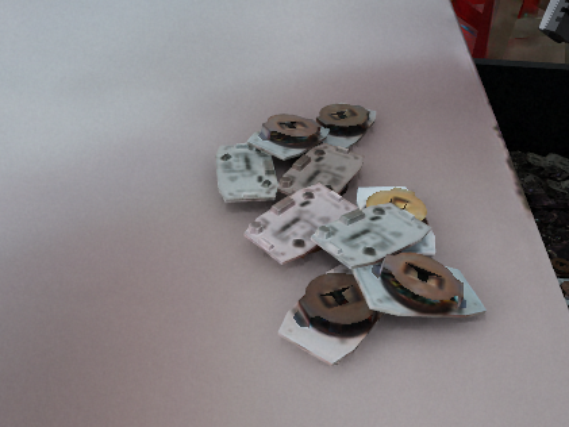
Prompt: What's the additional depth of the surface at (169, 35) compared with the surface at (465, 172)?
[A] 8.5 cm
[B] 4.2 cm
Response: [A] 8.5 cm

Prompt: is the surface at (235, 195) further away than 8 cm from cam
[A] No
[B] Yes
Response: [B] Yes

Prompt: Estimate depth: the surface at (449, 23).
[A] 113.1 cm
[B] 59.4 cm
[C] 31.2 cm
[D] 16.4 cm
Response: [C] 31.2 cm

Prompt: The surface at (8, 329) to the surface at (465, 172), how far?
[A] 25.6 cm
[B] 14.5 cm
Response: [B] 14.5 cm

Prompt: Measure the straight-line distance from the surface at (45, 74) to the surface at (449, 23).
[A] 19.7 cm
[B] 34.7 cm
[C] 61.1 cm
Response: [A] 19.7 cm

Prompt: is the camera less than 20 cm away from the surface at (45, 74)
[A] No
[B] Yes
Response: [A] No

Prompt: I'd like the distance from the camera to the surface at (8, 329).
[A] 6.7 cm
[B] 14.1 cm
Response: [B] 14.1 cm

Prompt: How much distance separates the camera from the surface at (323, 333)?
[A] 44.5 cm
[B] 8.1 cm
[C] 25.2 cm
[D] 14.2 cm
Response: [D] 14.2 cm

